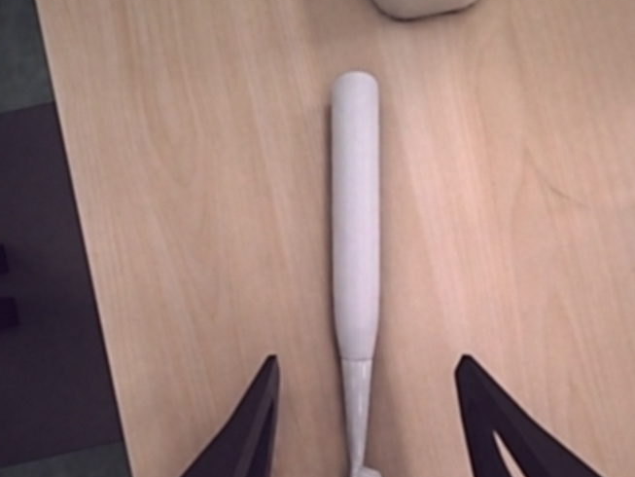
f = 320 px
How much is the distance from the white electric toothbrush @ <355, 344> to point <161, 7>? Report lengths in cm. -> 22.4
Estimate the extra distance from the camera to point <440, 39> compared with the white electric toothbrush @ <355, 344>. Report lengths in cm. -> 4.9
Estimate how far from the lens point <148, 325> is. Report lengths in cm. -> 18.1
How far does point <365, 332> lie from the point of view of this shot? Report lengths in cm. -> 15.3
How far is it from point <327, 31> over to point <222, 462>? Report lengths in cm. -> 22.1
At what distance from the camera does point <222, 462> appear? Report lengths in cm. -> 7.1
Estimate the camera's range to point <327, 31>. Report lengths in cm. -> 20.6
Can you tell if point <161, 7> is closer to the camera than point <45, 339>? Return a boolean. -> true
